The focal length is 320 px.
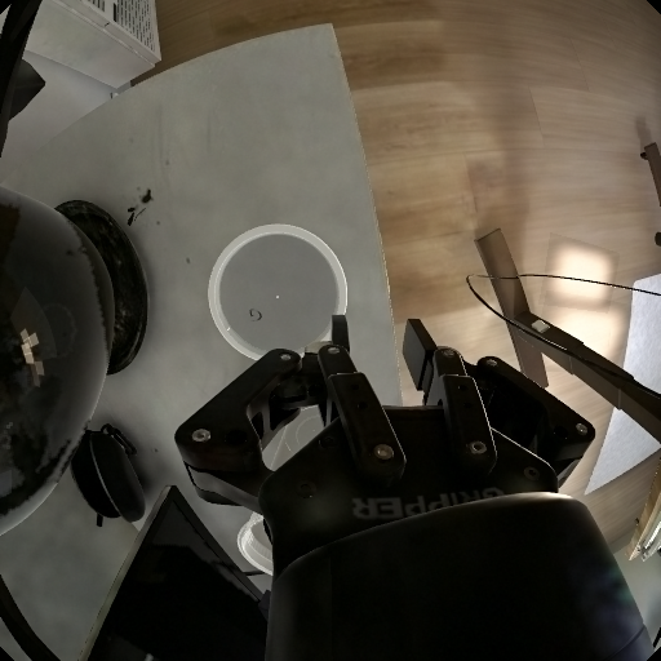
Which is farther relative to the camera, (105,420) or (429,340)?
(105,420)

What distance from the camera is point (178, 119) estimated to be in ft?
0.669

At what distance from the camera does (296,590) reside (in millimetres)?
38

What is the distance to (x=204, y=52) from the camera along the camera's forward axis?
61.9 cm

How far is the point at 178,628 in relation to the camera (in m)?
0.200

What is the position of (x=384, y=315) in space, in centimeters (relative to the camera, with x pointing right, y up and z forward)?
(4.6, 1.3, 26.5)

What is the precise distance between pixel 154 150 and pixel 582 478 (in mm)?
2109

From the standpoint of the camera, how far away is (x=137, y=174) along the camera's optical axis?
21.9 cm

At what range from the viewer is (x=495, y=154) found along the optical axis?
2.401 feet

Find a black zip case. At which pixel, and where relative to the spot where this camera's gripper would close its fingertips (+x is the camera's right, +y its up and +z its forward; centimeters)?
(110, 462), offset (-27.2, -14.8, 10.4)

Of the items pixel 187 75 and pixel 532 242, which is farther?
pixel 532 242

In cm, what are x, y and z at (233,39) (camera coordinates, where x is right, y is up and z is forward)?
(-28.4, 84.9, 60.9)

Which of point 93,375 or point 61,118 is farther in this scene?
point 61,118

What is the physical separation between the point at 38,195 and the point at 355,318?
372 mm

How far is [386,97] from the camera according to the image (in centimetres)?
68.7

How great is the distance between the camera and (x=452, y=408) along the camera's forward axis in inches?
3.39

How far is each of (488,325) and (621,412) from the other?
1.065 m

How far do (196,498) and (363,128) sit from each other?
89.1cm
